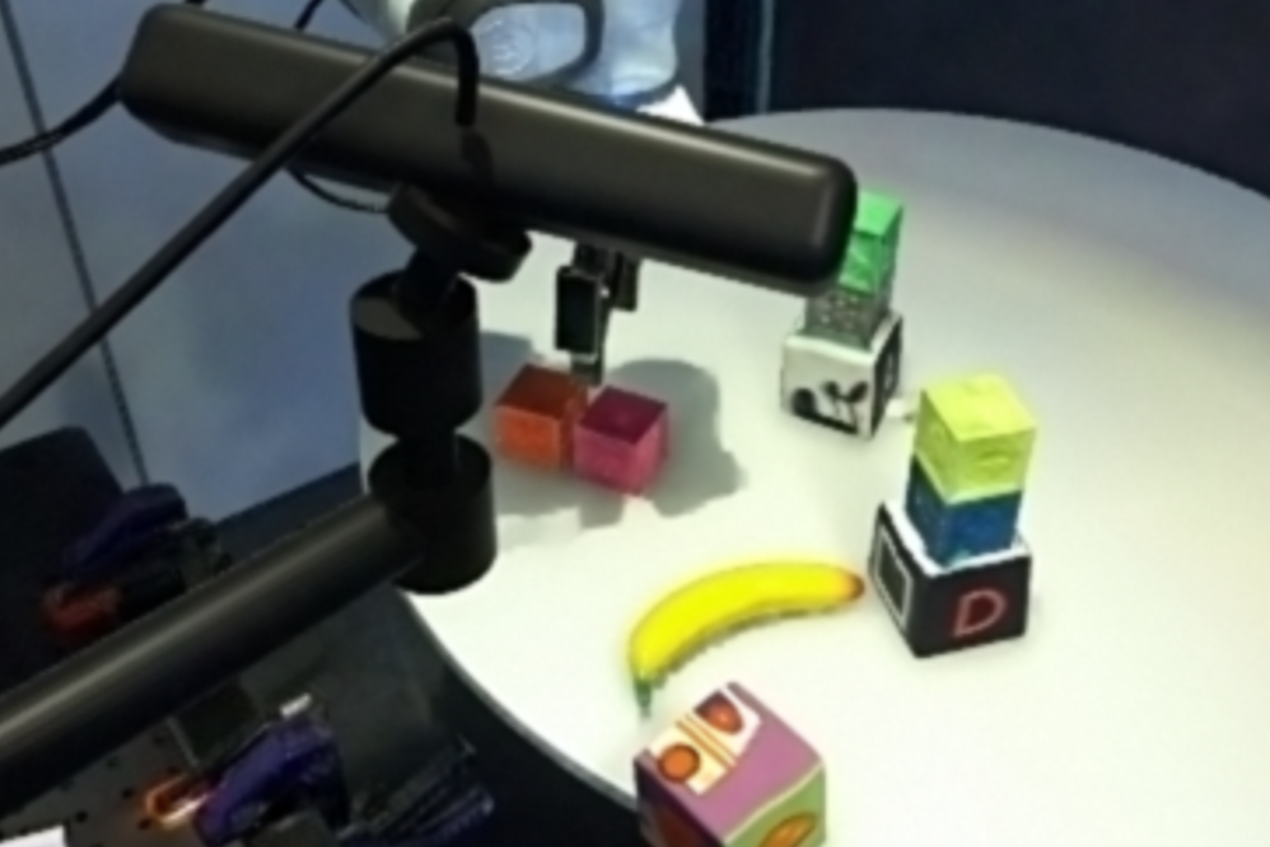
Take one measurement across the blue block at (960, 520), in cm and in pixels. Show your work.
Real span ~ 7.5 cm
Edge pixels: (903, 504), (1014, 536)
Span in the image = sqrt((1014 - 903)**2 + (536 - 504)**2) = 116 px
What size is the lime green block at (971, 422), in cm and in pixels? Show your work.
Real span ~ 7.5 cm
Edge pixels: (964, 378), (984, 496)
Span in the image = sqrt((984 - 964)**2 + (496 - 378)**2) = 120 px
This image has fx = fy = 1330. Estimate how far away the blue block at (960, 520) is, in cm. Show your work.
Distance = focal length * real span / span in the image = 1330 * 7.5 / 116 = 86.0 cm
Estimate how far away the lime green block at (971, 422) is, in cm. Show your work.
Distance = focal length * real span / span in the image = 1330 * 7.5 / 120 = 83.1 cm
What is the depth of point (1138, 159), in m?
1.486
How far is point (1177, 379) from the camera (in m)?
1.154
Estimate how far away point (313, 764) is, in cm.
72.4
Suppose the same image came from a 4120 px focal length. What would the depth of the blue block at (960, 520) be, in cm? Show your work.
Distance = focal length * real span / span in the image = 4120 * 7.5 / 116 = 266.4 cm
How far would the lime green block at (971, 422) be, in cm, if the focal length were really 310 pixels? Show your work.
Distance = focal length * real span / span in the image = 310 * 7.5 / 120 = 19.4 cm
